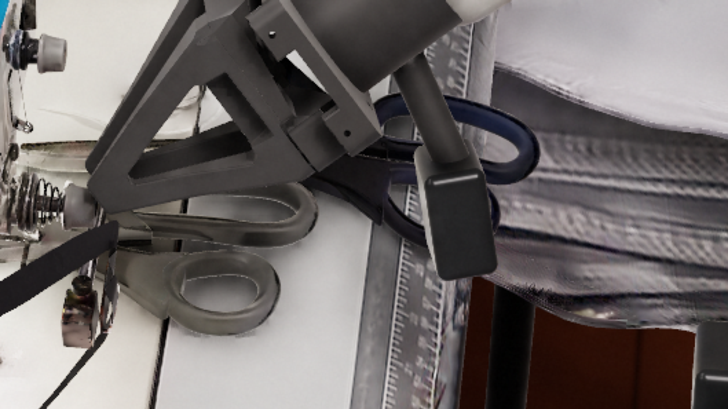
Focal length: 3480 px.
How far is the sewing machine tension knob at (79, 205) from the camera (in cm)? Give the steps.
Physical span ≈ 1.5 cm
Opposite edges: (79, 186), (79, 227)
Apparent span = 227 - 186 = 41 px
Depth = focal length · physical span / apparent span = 3480 · 1.5 / 41 = 127.3 cm
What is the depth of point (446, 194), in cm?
127.2
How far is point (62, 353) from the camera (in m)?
1.390
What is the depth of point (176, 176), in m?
1.260
